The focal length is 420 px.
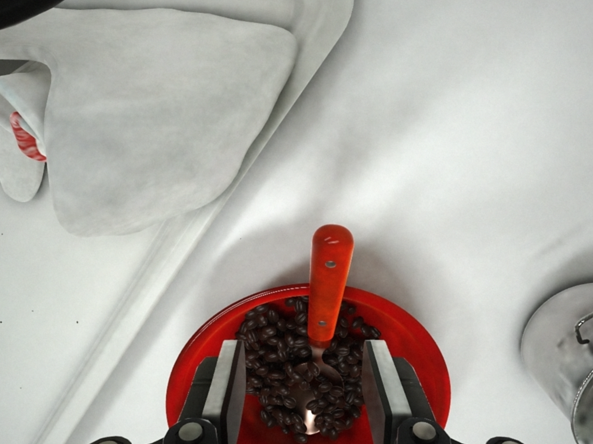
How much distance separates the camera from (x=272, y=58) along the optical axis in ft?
0.649

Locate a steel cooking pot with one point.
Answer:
(570, 328)

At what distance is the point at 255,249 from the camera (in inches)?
10.68

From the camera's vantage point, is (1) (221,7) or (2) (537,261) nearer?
(1) (221,7)

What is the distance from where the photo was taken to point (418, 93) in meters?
0.245

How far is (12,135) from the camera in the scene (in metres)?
0.233

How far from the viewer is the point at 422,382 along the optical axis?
0.258 metres

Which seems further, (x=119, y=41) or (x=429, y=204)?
(x=429, y=204)

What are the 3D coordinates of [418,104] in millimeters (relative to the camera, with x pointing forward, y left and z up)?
(247, -71, 69)

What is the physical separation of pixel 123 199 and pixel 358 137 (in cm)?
14.0

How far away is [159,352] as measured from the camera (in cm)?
29.2

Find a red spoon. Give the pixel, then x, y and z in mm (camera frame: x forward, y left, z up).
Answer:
[327,256], at (177, -13, -15)

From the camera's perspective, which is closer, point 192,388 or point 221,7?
point 192,388

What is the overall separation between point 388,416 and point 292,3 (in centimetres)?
20.5

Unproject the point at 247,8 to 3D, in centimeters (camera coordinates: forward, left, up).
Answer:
(22.5, 2.6, 11.4)

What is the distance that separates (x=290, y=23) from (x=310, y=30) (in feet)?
0.077

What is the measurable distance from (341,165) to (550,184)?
0.133 metres

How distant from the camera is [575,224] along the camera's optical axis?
10.82 inches

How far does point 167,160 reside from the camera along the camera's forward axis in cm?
17.0
